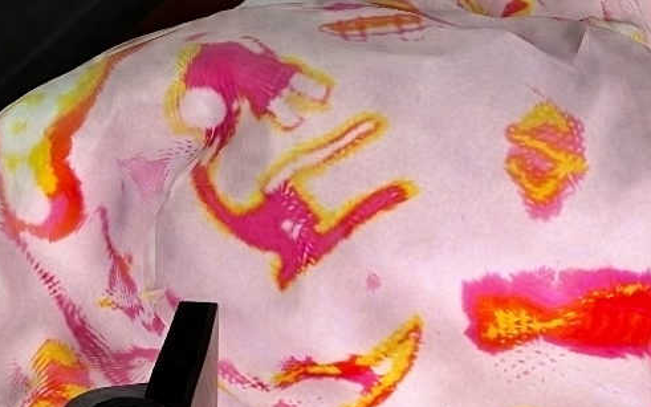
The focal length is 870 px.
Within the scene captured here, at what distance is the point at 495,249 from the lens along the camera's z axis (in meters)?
0.283

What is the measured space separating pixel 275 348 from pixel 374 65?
10.2cm

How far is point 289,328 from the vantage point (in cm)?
28.5

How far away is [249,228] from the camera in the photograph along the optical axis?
0.291m

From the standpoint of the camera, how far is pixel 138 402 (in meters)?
0.113

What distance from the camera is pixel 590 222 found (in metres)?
0.276

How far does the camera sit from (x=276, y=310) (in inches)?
11.44

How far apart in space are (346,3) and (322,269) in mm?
119

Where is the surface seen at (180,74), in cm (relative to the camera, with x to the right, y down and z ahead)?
(-5.0, -4.5, 30.0)

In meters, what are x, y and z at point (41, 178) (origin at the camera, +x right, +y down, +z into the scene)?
(-0.105, -0.009, 0.318)

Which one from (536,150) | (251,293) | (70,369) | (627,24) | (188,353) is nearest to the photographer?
(188,353)

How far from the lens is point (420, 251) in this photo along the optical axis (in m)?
0.279

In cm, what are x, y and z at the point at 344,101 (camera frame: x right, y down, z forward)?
(0.6, -3.4, 28.6)

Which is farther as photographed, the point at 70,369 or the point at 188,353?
the point at 70,369

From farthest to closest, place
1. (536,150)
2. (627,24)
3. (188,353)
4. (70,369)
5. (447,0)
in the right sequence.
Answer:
(627,24)
(447,0)
(70,369)
(536,150)
(188,353)

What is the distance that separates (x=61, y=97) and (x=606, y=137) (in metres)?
0.197

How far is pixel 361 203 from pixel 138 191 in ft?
0.311

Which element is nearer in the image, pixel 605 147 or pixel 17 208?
pixel 605 147

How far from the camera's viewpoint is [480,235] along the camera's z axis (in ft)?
0.929

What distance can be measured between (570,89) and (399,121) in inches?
2.25

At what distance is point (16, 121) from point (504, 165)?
0.187 meters

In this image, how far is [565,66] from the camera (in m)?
0.294

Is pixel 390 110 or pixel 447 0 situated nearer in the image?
pixel 390 110
